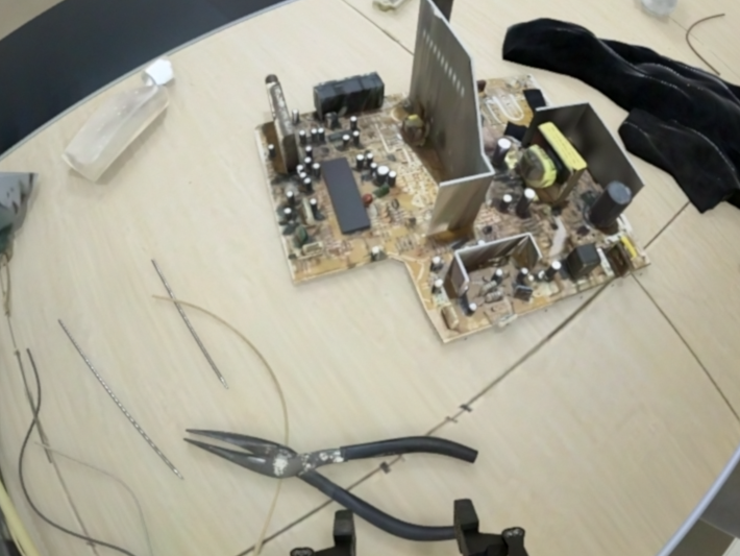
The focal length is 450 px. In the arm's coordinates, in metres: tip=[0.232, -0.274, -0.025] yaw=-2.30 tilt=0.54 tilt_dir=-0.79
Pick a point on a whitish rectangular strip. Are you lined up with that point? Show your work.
Whitish rectangular strip: at (393, 5)
Where the gripper would land: (394, 510)
Gap right in the image ≈ 0.039 m
Gap up in the image ≈ 0.444 m
Image right, in the arm's axes = (cos(yaw), sin(yaw)) = (cos(-2.30), sin(-2.30)) = (-0.666, -0.746)
Image up, in the arm's axes = (-sin(yaw), cos(yaw)) = (0.746, -0.666)
Move = gap right × image right + gap up × image up = 0.039 × (-0.666, -0.746) + 0.444 × (0.746, -0.666) = (0.305, -0.325) m
Target = tip + move = (0.232, -0.274) + (0.305, -0.325) = (0.537, -0.599) m
Distance to move = √(0.305² + (-0.325)²) = 0.446 m
Lined up (within 0.02 m)? 0.446 ≥ 0.02, so no
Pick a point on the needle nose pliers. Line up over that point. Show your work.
Needle nose pliers: at (287, 460)
Where the gripper would land: (394, 510)
Gap right in the image ≈ -0.058 m
Gap up in the image ≈ 0.032 m
Image right, in the arm's axes = (cos(yaw), sin(yaw)) = (cos(-2.30), sin(-2.30)) = (-0.666, -0.746)
Image up, in the arm's axes = (-sin(yaw), cos(yaw)) = (0.746, -0.666)
Move = gap right × image right + gap up × image up = -0.058 × (-0.666, -0.746) + 0.032 × (0.746, -0.666) = (0.062, 0.022) m
Target = tip + move = (0.232, -0.274) + (0.062, 0.022) = (0.294, -0.252) m
Distance to move = √(0.062² + 0.022²) = 0.066 m
Already lined up (within 0.02 m)? 0.066 ≥ 0.02, so no
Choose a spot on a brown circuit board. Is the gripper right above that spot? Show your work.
Brown circuit board: at (481, 251)
Where the gripper would land: (394, 510)
Gap right in the image ≈ 0.065 m
Gap up in the image ≈ 0.149 m
Image right, in the arm's axes = (cos(yaw), sin(yaw)) = (cos(-2.30), sin(-2.30)) = (-0.666, -0.746)
Image up, in the arm's axes = (-sin(yaw), cos(yaw)) = (0.746, -0.666)
Move = gap right × image right + gap up × image up = 0.065 × (-0.666, -0.746) + 0.149 × (0.746, -0.666) = (0.068, -0.148) m
Target = tip + move = (0.232, -0.274) + (0.068, -0.148) = (0.300, -0.422) m
Distance to move = √(0.068² + (-0.148)²) = 0.163 m
Lined up (within 0.02 m)? 0.163 ≥ 0.02, so no
